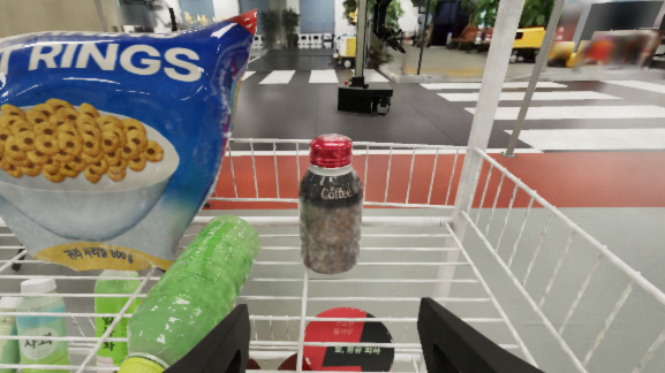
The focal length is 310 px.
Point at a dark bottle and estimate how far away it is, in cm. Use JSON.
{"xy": [329, 250], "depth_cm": 28.7}
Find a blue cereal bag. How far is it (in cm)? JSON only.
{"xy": [77, 175], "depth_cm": 27.6}
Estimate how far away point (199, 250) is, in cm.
24.8
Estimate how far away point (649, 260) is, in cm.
127.7
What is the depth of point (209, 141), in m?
0.265
